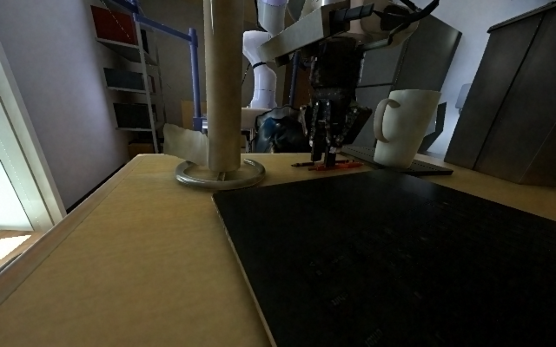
If I drew a straight line from the white mug at [399, 130] to the paper towel holder at [180, 167], how long would it be (cm)?
Roughly 40.5 centimetres.
Give the depth of the white mug at [399, 130] relative to the camera. [cm]
Roughly 34.1 centimetres.
The spot at pixel [175, 306] and the paper towel holder at [180, 167]: how much farther off is the second one (cm)?
Roughly 15.8 centimetres.
How far back from the lens is the long tube at [230, 14] (cm)?
Roughly 19.2 centimetres.
